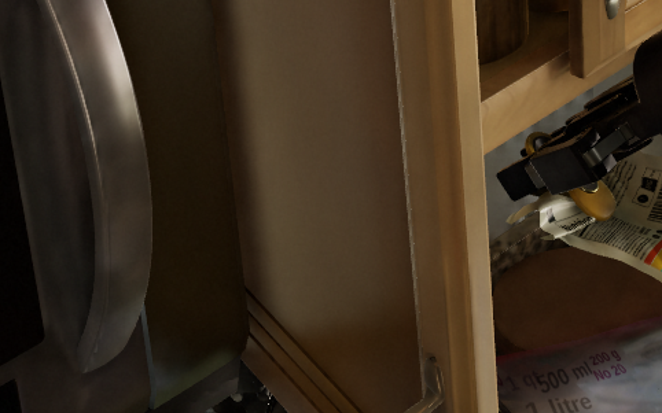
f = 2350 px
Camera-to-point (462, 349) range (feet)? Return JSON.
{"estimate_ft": 3.5}
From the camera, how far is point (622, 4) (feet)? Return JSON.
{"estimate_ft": 5.3}
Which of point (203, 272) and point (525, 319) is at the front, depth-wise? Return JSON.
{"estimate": "point (203, 272)"}
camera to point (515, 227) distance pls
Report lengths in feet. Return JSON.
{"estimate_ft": 7.2}
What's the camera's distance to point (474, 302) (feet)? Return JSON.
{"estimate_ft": 3.5}
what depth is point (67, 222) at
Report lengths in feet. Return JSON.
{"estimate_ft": 3.9}
